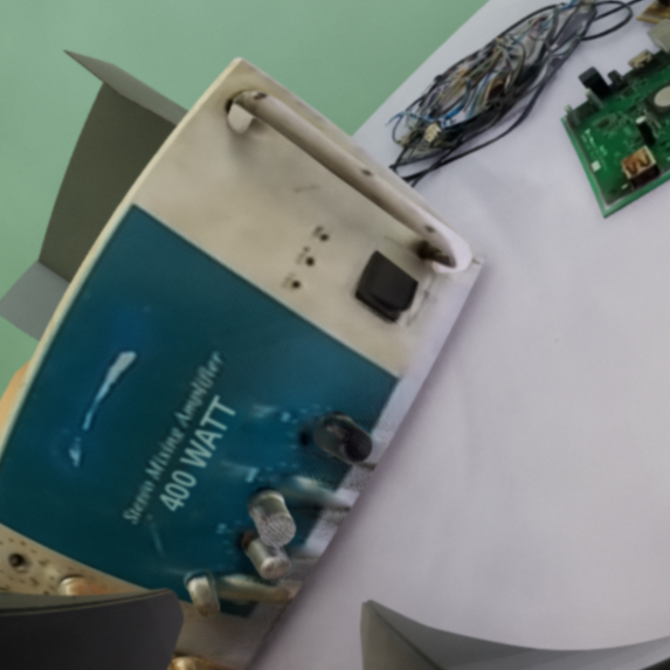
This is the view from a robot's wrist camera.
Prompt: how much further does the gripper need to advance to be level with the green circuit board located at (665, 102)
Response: ~0.080 metres

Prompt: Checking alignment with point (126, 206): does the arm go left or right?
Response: left

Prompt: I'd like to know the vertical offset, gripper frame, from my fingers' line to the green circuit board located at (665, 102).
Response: up by 0.152 metres

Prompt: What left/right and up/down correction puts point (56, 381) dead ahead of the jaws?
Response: left by 0.078 metres; up by 0.039 metres

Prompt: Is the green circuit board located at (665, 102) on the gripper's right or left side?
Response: right

